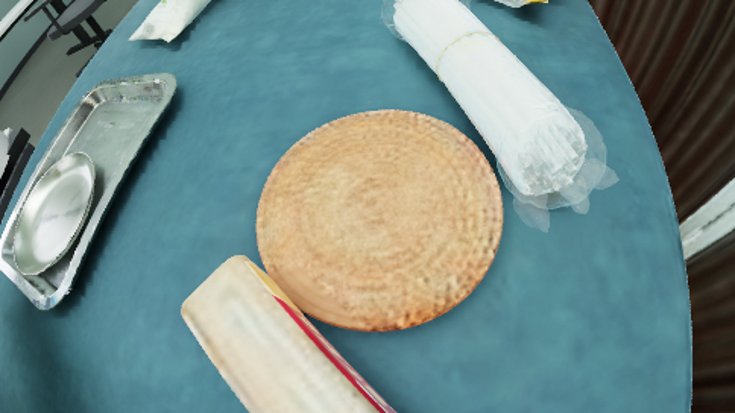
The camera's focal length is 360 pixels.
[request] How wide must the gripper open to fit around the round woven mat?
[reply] 15.1 cm
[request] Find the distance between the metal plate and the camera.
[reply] 28.8 cm
